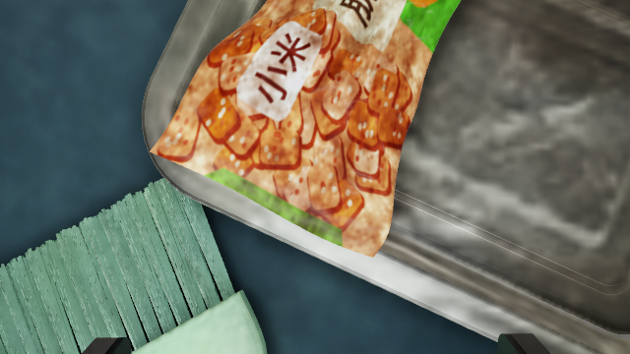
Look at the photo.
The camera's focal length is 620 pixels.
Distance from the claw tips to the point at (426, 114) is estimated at 0.148 m.
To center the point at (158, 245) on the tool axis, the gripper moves 0.067 m left and 0.001 m up.
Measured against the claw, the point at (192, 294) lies left.
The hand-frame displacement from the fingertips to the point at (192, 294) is 0.052 m left, 0.018 m down and 0.109 m forward.
